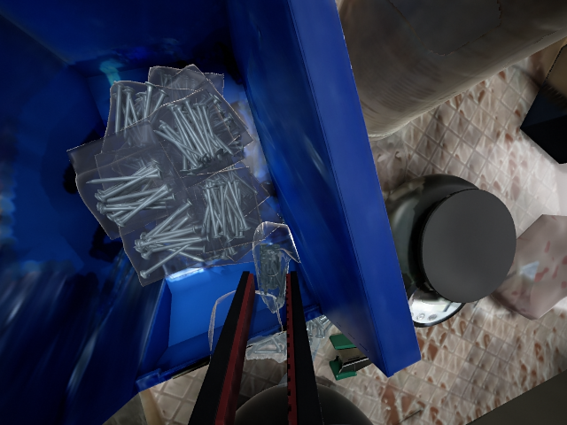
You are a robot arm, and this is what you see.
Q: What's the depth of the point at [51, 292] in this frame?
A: It's about 82 mm away.
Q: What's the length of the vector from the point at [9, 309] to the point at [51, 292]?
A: I get 14 mm.
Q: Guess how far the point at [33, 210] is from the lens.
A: Approximately 85 mm.
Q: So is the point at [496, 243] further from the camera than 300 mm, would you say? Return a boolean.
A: false
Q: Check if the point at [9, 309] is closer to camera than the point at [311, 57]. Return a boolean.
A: false
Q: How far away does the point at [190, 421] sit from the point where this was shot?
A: The point at [190, 421] sits about 61 mm away.
